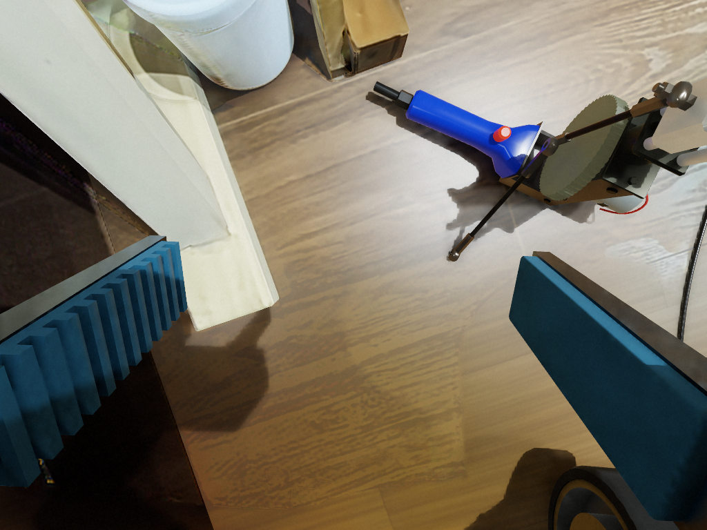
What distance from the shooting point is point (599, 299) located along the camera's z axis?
0.06 m

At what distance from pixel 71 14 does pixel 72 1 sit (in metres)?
0.02

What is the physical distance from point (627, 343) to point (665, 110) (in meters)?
0.27

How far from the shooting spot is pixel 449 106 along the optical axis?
36.9 cm

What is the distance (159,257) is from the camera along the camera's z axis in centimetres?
7.6

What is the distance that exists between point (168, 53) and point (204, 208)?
0.15 meters

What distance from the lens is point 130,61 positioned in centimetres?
36.1

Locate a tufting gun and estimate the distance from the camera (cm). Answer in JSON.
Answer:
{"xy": [587, 156], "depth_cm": 29.2}

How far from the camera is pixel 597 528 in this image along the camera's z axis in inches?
13.58

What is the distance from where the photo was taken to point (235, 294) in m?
0.38

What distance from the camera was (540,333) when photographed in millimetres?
74

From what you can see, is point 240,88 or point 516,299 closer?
point 516,299

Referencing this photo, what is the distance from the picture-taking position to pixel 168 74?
363mm

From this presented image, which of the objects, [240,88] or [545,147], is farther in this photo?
[240,88]

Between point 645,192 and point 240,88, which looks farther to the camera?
point 240,88

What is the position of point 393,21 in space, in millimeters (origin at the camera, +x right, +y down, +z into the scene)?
(35, -217, 347)

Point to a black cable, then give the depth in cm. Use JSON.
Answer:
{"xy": [688, 288], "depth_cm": 41.6}

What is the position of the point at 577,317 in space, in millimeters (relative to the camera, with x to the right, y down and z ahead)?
(36, 8, 62)

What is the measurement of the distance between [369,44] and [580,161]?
0.673 ft
